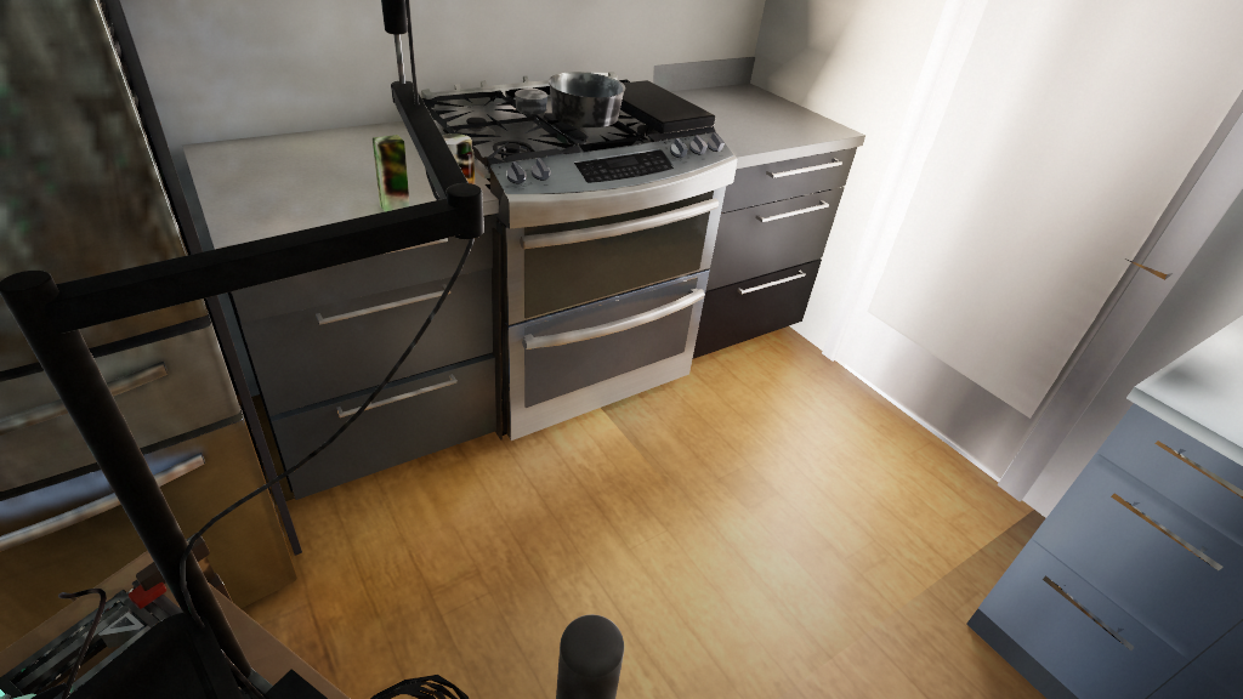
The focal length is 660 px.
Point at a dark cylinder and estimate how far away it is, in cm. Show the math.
Location: (596, 678)
Opposite edges: (559, 655), (622, 660)
Size in the image = √((622 − 559)² + (660 − 655)²) = 63 px
Physical size ≈ 9.6 cm
Distance = focal length × physical size ÷ size in the image = 660 × 9.6 ÷ 63 = 100.6 cm
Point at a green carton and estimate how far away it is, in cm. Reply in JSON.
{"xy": [392, 178], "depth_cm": 155.2}
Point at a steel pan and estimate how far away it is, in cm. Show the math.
Location: (585, 94)
Opposite edges: (551, 99), (621, 99)
Size in the image = 621 − 551 = 70 px
Physical size ≈ 20.7 cm
Distance = focal length × physical size ÷ size in the image = 660 × 20.7 ÷ 70 = 195.2 cm
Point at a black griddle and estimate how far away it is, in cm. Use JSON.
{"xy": [660, 117], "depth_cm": 198.9}
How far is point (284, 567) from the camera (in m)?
1.701
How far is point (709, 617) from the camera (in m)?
1.820
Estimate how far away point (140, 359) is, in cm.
120.7
